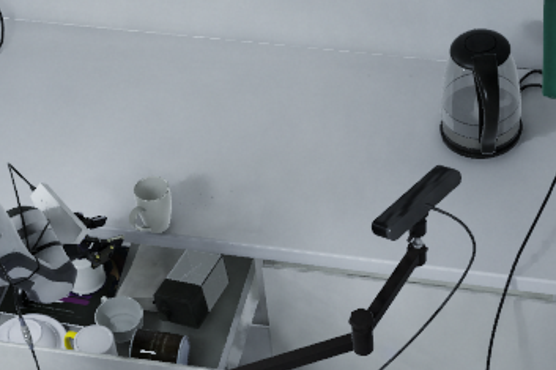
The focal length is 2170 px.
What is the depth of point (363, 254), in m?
4.180
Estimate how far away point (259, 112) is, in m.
4.475
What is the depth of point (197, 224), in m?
4.281
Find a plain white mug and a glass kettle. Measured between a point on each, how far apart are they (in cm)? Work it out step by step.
Plain white mug: at (156, 219), depth ≈ 423.3 cm
Glass kettle: at (484, 79), depth ≈ 413.4 cm
Gap across the image ≈ 67.9 cm
Depth gap = 423.3 − 413.4 = 9.9 cm
Distance = √(gap across the image² + depth gap²) = √(67.9² + 9.9²) = 68.6 cm
